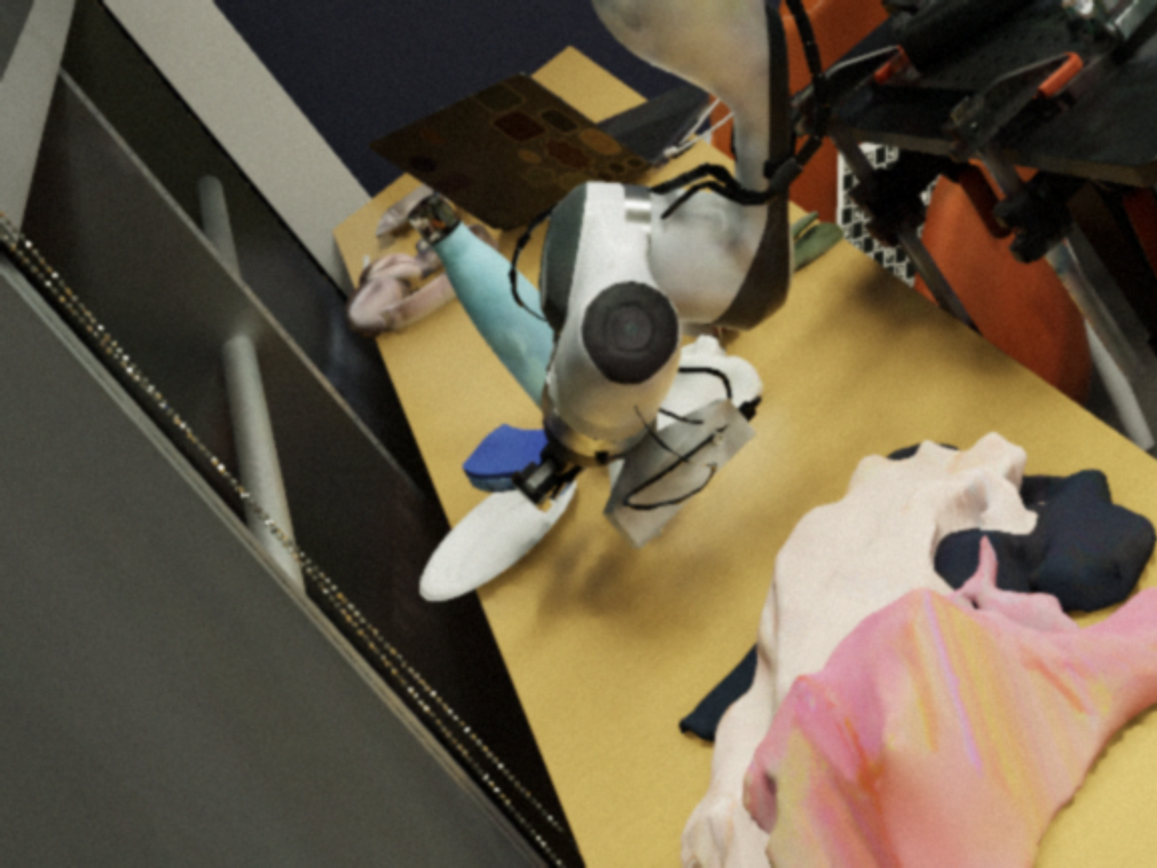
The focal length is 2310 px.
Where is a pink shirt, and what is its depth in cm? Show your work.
Pixel: (931, 710)
Edge pixels: (860, 621), (1064, 805)
Size in pixels = sqrt((1064 - 860)^2 + (805 - 621)^2) = 275 px
True size ≈ 16.3 cm
Distance = focal length * true size / size in pixels = 2310 * 16.3 / 275 = 136.9 cm
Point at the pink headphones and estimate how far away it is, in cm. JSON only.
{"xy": [378, 294], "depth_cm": 282.9}
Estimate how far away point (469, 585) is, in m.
1.99
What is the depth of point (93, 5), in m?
3.34
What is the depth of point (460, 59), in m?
3.50
